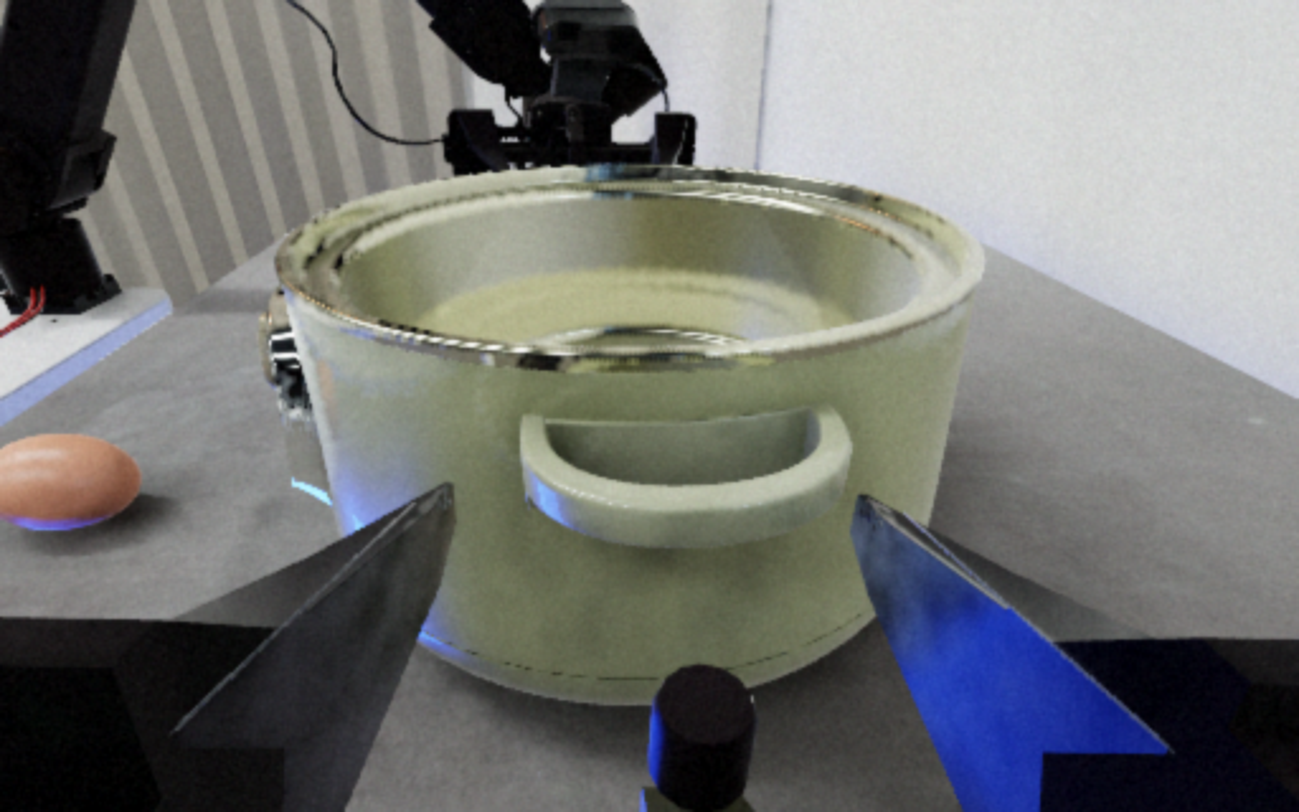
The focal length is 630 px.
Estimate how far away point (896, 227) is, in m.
0.263
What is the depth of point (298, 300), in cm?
16.7
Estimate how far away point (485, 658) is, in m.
0.187
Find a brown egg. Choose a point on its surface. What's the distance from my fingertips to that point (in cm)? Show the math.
Where the fingertips would meet: at (656, 510), depth ≈ 14.0 cm
Brown egg: at (62, 498), depth ≈ 26.9 cm
Ahead = object depth − fingertip depth = 26.9 − 14.0 = 12.9 cm
Right of the fingertips ≈ -25.1 cm
Down from the fingertips ≈ 1.6 cm
Total distance = √(ahead² + right² + down²) = √(12.9² + (-25.1)² + 1.6²) = 28.3 cm
